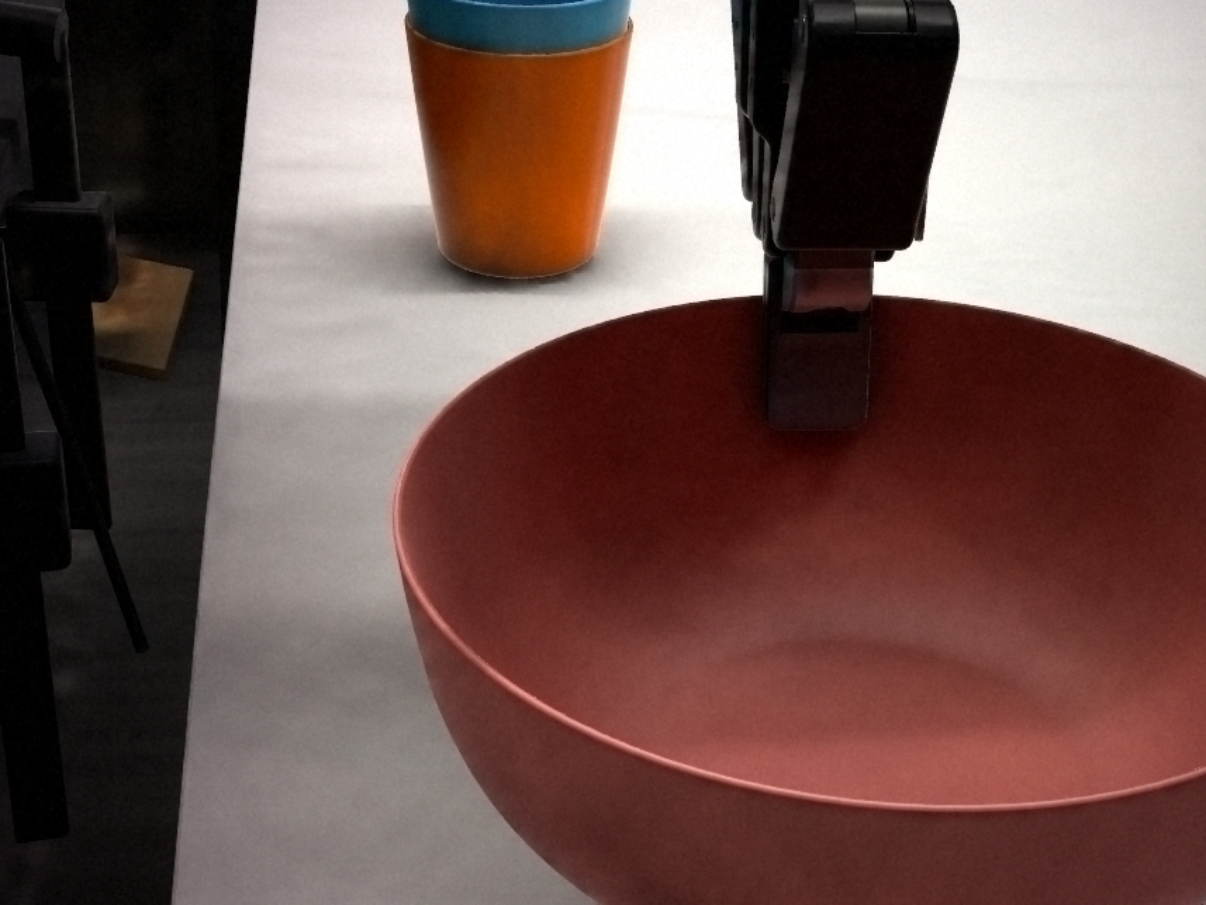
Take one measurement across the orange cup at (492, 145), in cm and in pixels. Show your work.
Physical size ≈ 6.5 cm
Edge pixels: (422, 144), (614, 148)
Size in the image = sqrt((614 - 422)^2 + (148 - 144)^2) = 192 px
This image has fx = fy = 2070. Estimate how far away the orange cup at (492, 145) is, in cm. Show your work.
Distance from the camera = focal length * physical size / size in the image = 2070 * 6.5 / 192 = 70.1 cm
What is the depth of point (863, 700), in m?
0.41
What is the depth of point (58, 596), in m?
2.26
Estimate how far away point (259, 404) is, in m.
0.62
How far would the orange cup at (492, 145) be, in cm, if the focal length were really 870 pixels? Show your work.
Distance from the camera = focal length * physical size / size in the image = 870 * 6.5 / 192 = 29.5 cm
